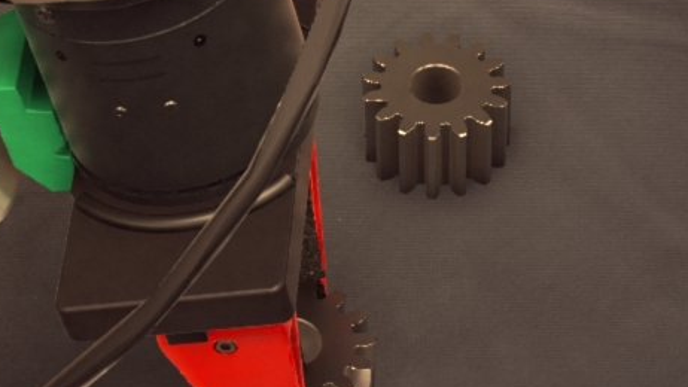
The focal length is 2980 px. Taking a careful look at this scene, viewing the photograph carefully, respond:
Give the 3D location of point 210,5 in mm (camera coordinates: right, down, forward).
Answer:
(-27, -39, 610)

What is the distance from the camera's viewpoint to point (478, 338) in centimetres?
81.0

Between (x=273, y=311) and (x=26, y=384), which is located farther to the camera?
(x=26, y=384)

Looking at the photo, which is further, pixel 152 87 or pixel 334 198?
pixel 334 198

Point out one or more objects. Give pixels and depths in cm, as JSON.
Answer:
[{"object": "gear", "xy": [423, 96], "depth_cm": 85.3}]

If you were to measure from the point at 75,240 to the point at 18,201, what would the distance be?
0.205 metres

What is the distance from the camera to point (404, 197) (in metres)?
0.845

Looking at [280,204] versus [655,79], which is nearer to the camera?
[280,204]

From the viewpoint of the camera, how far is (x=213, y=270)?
0.631m

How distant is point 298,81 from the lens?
53.0 centimetres

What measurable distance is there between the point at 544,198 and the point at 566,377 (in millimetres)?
65

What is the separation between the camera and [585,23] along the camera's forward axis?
89.1 centimetres

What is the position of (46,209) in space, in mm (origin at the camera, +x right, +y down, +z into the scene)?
(-84, 4, 845)

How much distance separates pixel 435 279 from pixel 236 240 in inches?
7.71

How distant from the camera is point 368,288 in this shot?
0.823 meters

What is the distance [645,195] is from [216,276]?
0.242 m

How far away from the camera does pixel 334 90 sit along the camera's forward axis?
87.4cm

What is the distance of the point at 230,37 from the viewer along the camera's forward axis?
2.027 feet
